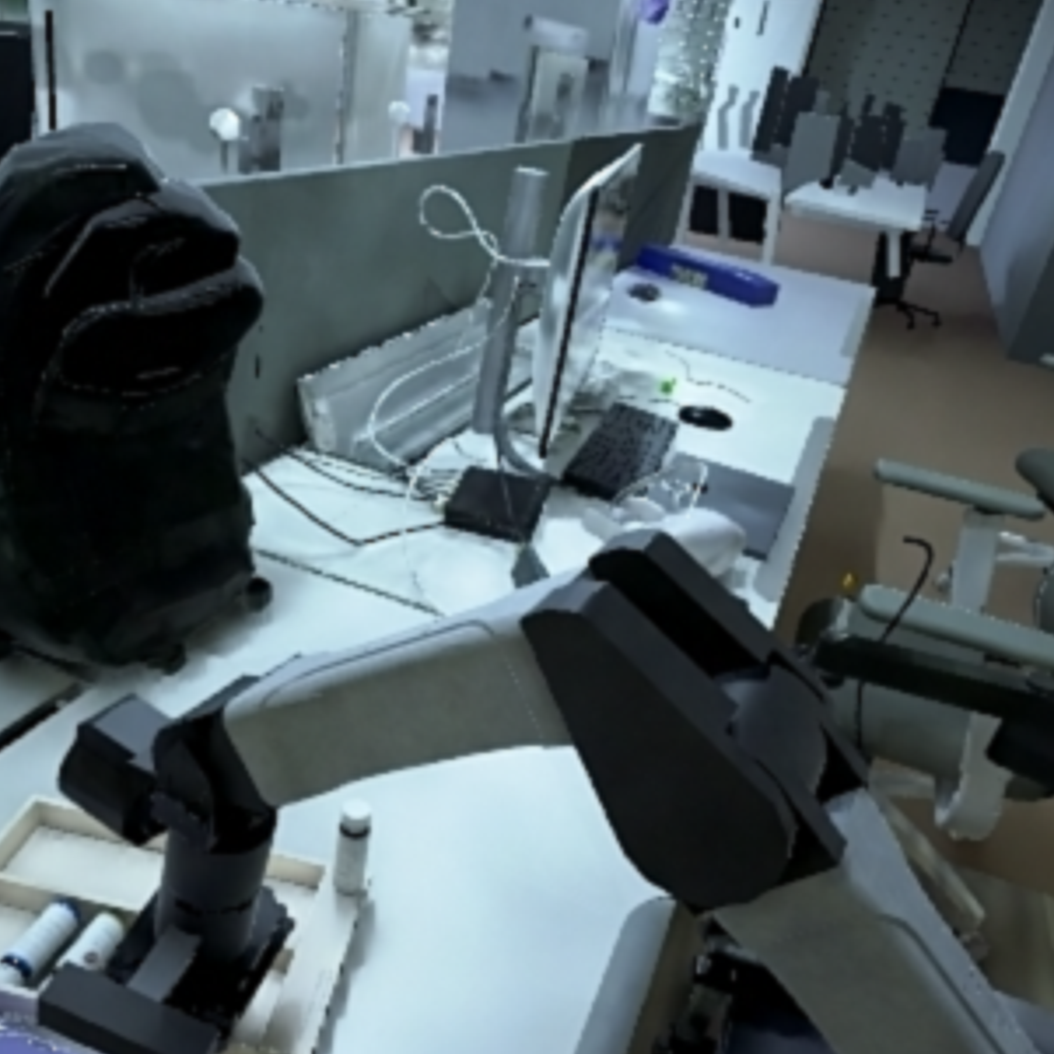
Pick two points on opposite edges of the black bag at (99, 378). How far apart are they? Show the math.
Actual size ≈ 51.6 cm
Edge pixels: (83, 661), (114, 123)
Apparent size = sqrt((114 - 83)^2 + (661 - 123)^2) = 539 px
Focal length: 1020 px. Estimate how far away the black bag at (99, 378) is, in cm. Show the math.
Depth = focal length * actual size / apparent size = 1020 * 51.6 / 539 = 97.6 cm
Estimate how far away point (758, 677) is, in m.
0.386
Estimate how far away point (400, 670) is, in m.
0.415
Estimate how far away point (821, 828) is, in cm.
34.7
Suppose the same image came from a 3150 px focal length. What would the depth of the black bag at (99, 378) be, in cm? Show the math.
Depth = focal length * actual size / apparent size = 3150 * 51.6 / 539 = 301.6 cm
